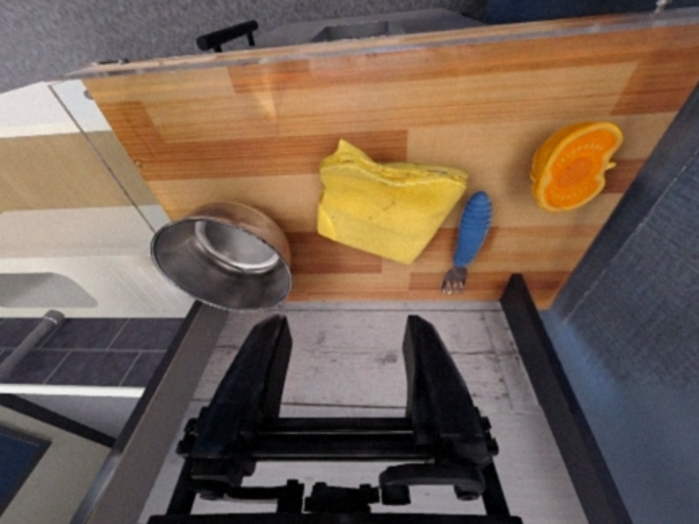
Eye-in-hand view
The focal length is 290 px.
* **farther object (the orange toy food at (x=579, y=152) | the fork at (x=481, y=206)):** the fork
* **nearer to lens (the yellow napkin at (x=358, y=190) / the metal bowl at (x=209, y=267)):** the yellow napkin
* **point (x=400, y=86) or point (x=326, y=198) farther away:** point (x=326, y=198)
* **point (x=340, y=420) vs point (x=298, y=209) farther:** point (x=298, y=209)
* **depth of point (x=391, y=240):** 26 centimetres
